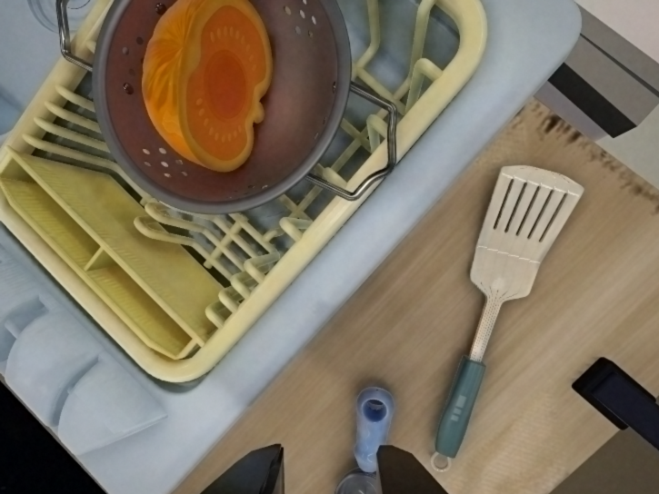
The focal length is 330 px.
[request] How much lateral travel brings the tool tip in line with the orange toy food slice? A rough figure will do. Tell me briefly.
[reply] About 0.04 m left.
[request] how much do we translate the arm in the plane perpendicular to the gripper's axis to target the spatula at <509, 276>
A rough figure will do. Answer in a sentence.
[reply] That's 0.10 m right and 0.07 m up.
[request] Tell me which is closer to the gripper: the point at <185, 425> or the yellow dish rack at <121, 289>. Answer in a sentence.
[reply] The point at <185, 425> is closer.
[request] Fingertips to the point at <256, 153>: how far? A rough figure will do. Tell me briefly.
[reply] Close to 0.13 m.
[request] distance from camera to the orange toy food slice? A rough figure will do. Tell me briefly.
[reply] Close to 0.12 m.
[request] tell me up or down in the wrist image to point at the orange toy food slice
Tell me briefly.
[reply] In the picture, up.
